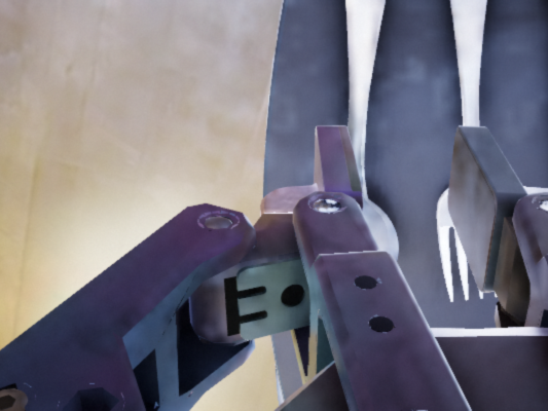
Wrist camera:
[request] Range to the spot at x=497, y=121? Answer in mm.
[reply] 271 millimeters
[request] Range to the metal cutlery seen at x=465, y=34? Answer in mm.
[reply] 248 millimeters
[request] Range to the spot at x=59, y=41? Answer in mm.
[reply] 1015 millimeters
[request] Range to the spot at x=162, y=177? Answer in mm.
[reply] 1121 millimeters
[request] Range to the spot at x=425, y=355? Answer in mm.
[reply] 86 millimeters
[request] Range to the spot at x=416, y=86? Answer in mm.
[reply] 265 millimeters
